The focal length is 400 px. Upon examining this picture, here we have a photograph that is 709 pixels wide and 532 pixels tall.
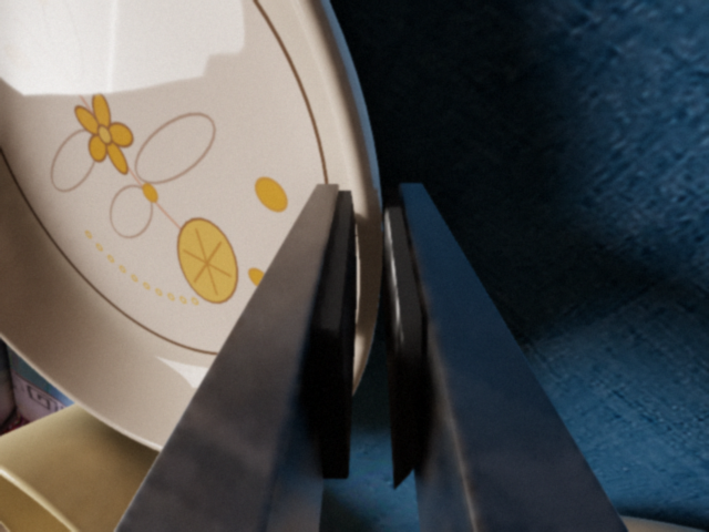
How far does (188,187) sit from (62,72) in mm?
50

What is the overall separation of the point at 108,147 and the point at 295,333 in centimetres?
12.1

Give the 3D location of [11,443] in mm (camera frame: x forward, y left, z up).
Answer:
(144, 124, -64)

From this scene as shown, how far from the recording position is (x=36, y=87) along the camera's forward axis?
125mm

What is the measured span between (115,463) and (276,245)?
105mm

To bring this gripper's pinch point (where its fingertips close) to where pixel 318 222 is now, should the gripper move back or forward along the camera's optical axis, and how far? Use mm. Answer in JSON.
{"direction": "back", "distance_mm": 21}

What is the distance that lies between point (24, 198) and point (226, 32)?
0.396 ft

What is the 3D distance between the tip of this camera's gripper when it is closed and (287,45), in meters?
0.045

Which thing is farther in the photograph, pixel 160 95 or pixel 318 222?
pixel 160 95

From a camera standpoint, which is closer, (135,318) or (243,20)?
(243,20)

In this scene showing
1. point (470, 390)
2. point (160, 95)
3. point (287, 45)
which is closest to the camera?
point (470, 390)

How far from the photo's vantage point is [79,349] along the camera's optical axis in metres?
0.161

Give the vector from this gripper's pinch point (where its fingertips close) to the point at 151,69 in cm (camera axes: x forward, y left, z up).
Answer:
(2.6, 5.5, 4.7)

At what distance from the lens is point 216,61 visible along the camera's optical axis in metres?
0.094

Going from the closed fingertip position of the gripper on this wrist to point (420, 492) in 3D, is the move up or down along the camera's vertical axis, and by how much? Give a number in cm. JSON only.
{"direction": "down", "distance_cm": 2.8}

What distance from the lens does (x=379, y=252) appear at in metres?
0.066

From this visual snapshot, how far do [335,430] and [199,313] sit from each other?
114 millimetres

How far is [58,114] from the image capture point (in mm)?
127

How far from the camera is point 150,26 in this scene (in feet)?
0.319

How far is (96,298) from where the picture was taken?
0.165 meters

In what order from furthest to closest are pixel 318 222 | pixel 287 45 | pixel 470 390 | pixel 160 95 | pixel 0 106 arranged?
pixel 0 106
pixel 160 95
pixel 287 45
pixel 318 222
pixel 470 390

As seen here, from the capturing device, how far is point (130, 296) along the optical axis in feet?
0.517

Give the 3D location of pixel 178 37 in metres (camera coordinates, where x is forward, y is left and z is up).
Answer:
(0.095, 0.042, 0.055)

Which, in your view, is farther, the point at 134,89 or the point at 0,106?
the point at 0,106

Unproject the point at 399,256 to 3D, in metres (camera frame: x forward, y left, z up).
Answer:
(0.048, -0.005, 0.001)

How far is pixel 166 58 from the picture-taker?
0.100 m

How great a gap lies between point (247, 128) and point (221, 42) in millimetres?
19
